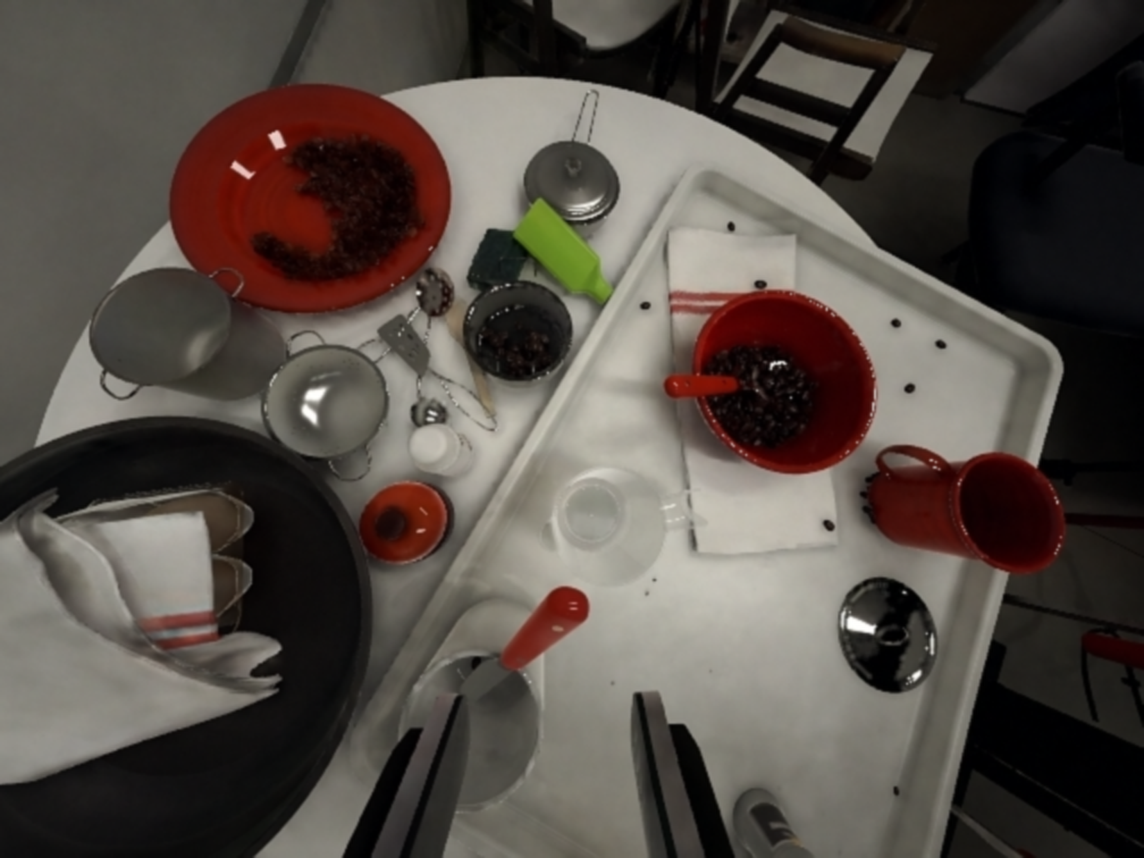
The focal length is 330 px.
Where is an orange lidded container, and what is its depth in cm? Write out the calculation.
Pixel: (403, 529)
Endpoints: (406, 482), (406, 563)
Apparent span = 563 − 482 = 81 px
Physical span ≈ 6.3 cm
Depth = focal length × physical span / apparent span = 330 × 6.3 / 81 = 25.7 cm
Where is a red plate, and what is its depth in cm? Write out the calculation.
Pixel: (231, 202)
Endpoints: (170, 199), (452, 199)
Apparent span = 452 − 170 = 282 px
Physical span ≈ 26.1 cm
Depth = focal length × physical span / apparent span = 330 × 26.1 / 282 = 30.5 cm
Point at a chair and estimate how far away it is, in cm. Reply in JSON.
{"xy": [810, 113], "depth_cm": 73.9}
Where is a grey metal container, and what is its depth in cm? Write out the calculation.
Pixel: (129, 342)
Endpoints: (186, 394), (189, 268)
Apparent span = √((189 − 186)² + (394 − 268)²) = 126 px
Physical span ≈ 9.8 cm
Depth = focal length × physical span / apparent span = 330 × 9.8 / 126 = 25.7 cm
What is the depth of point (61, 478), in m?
0.25
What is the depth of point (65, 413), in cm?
29.6
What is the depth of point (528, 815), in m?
0.27
